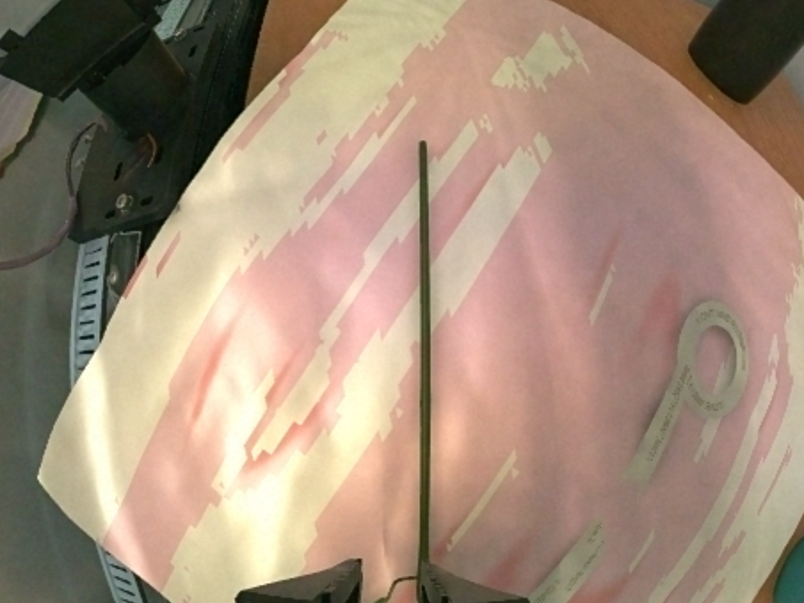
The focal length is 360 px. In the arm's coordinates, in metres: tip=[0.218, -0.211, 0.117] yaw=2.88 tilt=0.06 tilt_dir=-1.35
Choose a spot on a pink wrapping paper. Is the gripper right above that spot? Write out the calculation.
Pink wrapping paper: at (232, 333)
Going straight down, the gripper lands at: (395, 544)
Offset right in the picture: about -0.086 m
Offset up in the picture: about 0.113 m
Picture right, in the arm's axes = (cos(yaw), sin(yaw)) = (cos(2.88), sin(2.88)) = (-0.966, 0.259)
Picture up, in the arm's axes = (-sin(yaw), cos(yaw)) = (-0.259, -0.966)
Move = offset right * picture right + offset up * picture up = -0.086 * (-0.966, 0.259) + 0.113 * (-0.259, -0.966) = (0.054, -0.131) m
Target = tip + move = (0.218, -0.211) + (0.054, -0.131) = (0.272, -0.342) m
Distance to move = sqrt(0.054^2 + (-0.131)^2) = 0.142 m
Lined up (within 0.02 m)? 0.142 >= 0.02, so no
